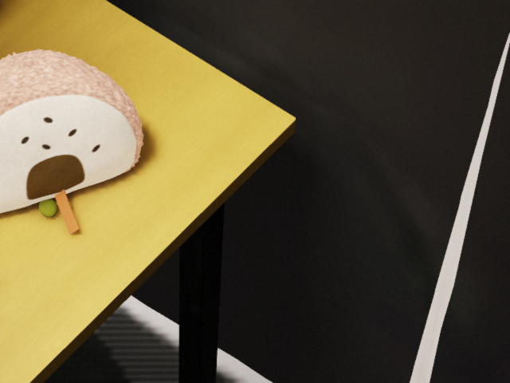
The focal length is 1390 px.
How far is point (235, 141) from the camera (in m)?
1.598
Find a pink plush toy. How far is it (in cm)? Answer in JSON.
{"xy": [9, 124], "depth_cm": 145.9}
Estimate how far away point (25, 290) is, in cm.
147.2
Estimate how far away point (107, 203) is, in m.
1.542
